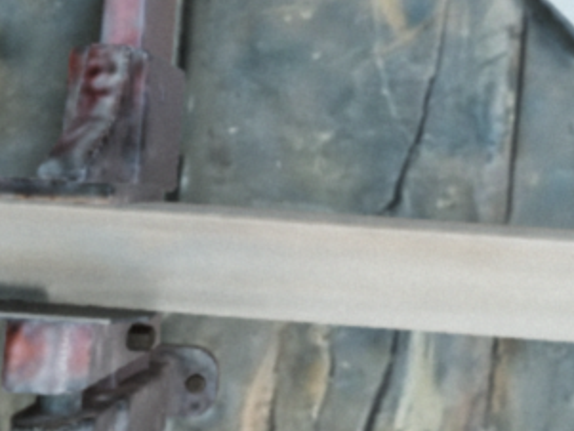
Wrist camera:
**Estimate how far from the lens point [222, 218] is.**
20.6 centimetres

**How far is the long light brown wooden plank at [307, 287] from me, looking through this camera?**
20.1 centimetres

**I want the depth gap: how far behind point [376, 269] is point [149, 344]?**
8.6 centimetres

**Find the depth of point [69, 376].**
24.7 centimetres

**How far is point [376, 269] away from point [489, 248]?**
3.3 centimetres

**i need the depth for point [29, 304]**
21.6 centimetres

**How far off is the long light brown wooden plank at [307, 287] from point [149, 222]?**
5.0 centimetres

